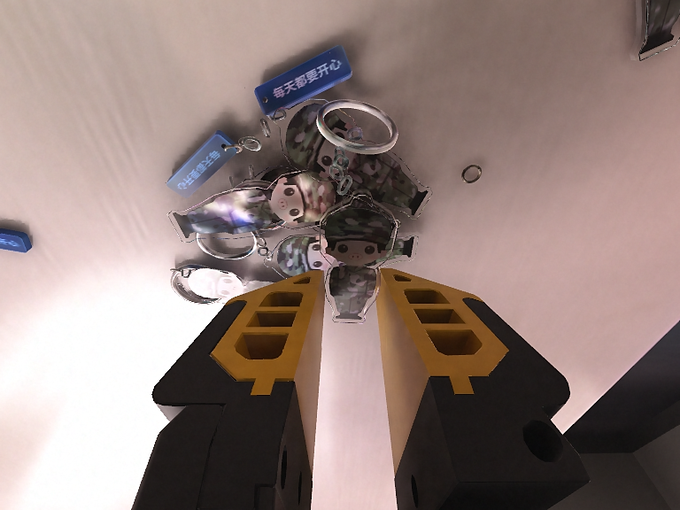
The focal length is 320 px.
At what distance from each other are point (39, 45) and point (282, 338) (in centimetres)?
10.9

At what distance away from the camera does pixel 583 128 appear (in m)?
0.11

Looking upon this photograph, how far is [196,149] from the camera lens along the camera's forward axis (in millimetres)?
111

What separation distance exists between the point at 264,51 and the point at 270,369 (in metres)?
0.09

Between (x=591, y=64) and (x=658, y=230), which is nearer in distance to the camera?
(x=591, y=64)

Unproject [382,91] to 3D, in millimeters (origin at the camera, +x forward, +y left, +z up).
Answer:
(102, -14, 53)

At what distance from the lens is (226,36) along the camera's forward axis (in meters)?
0.09

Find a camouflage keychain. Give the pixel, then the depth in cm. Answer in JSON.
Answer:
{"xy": [668, 19], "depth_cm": 9.0}

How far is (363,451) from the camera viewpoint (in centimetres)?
28.6

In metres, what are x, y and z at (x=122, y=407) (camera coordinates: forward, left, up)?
(0.220, 0.151, -0.106)

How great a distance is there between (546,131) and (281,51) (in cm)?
9.4

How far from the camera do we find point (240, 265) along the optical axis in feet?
0.47

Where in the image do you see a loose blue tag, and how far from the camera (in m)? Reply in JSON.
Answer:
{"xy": [19, 238], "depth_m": 0.127}

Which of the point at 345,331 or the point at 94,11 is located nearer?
the point at 94,11

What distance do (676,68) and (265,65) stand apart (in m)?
0.13

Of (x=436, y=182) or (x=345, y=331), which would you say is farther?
(x=345, y=331)

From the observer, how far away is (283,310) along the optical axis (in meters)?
0.09

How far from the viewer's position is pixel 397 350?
0.09 meters

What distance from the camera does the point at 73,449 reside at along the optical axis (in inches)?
10.16
